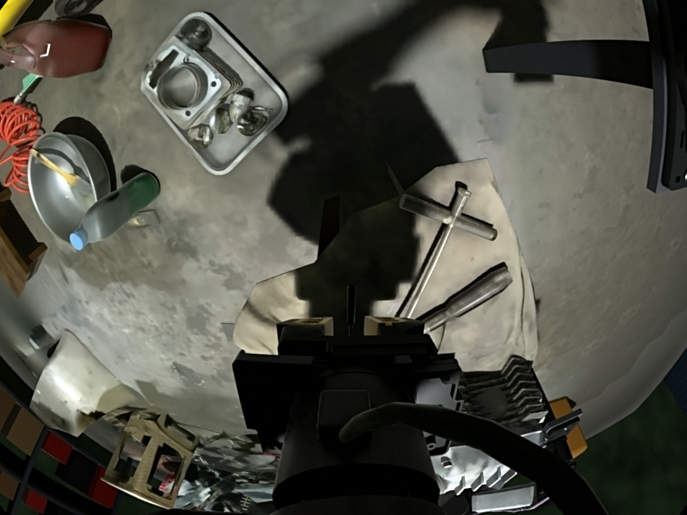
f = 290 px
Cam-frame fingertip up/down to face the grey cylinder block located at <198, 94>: up
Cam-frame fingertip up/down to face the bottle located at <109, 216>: up
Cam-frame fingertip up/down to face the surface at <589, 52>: up
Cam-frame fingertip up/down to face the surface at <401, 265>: up
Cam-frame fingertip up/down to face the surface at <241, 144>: up
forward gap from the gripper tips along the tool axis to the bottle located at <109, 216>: 171 mm
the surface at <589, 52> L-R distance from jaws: 241 mm to the right
